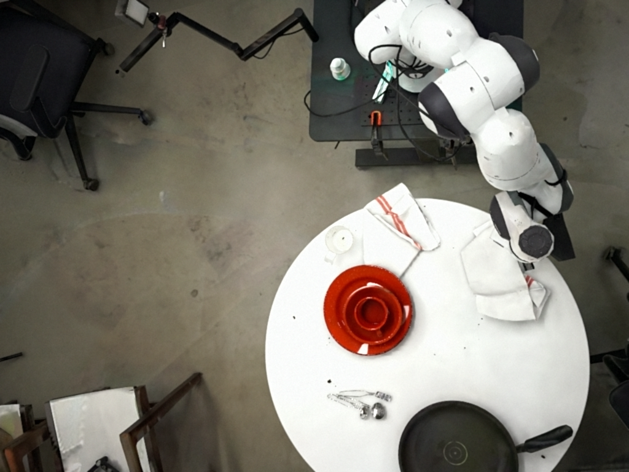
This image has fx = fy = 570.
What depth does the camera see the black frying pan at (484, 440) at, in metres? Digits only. 1.57
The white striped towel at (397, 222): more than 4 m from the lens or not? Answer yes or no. No
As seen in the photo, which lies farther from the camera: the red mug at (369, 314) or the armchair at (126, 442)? armchair
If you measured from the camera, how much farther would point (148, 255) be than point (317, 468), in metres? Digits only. 1.00
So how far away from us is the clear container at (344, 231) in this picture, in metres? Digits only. 1.70
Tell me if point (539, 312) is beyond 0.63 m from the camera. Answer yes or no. Yes
